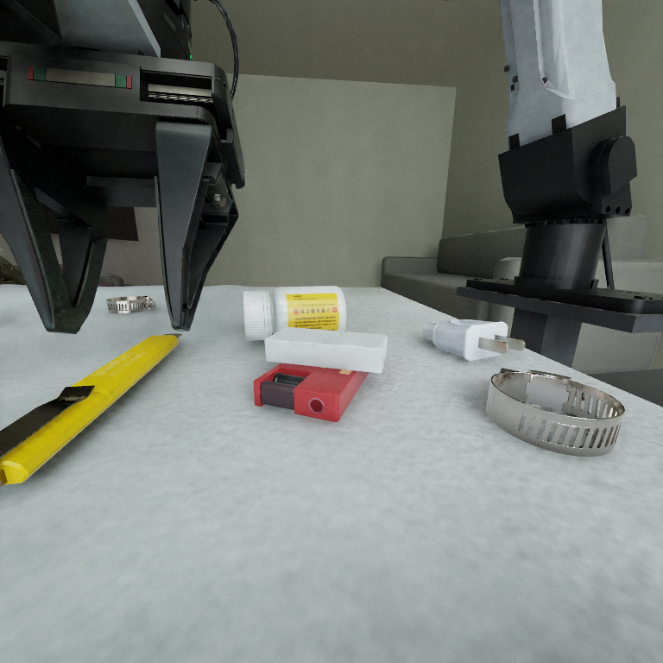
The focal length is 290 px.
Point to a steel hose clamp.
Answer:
(138,300)

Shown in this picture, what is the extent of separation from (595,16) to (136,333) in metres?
0.410

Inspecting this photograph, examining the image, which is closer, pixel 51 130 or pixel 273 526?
pixel 273 526

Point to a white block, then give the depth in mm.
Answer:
[335, 344], 119 mm

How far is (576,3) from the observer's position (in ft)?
0.681

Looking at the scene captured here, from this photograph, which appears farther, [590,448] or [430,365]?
[430,365]

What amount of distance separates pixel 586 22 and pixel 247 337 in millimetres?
333

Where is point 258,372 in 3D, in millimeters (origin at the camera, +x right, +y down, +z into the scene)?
(-36, 20, 146)

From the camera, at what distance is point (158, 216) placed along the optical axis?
0.382ft

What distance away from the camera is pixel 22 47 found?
0.105 meters

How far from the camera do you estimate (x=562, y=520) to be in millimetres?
65

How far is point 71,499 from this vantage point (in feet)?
0.227

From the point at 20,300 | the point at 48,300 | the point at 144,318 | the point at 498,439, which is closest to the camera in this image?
the point at 498,439

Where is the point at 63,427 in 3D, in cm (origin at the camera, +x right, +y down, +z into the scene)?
(-7.5, 2.7, 8.2)

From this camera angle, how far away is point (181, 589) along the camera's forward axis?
0.167 feet

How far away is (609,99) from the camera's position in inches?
8.97

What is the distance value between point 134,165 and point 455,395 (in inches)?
7.24

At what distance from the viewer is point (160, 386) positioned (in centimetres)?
12.9

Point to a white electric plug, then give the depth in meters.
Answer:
(485,337), 0.164 meters

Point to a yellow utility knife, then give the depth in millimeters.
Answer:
[109, 382], 107 millimeters

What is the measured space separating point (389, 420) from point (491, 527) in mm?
44

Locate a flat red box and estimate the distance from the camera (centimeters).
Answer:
[279,389], 10.6 centimeters
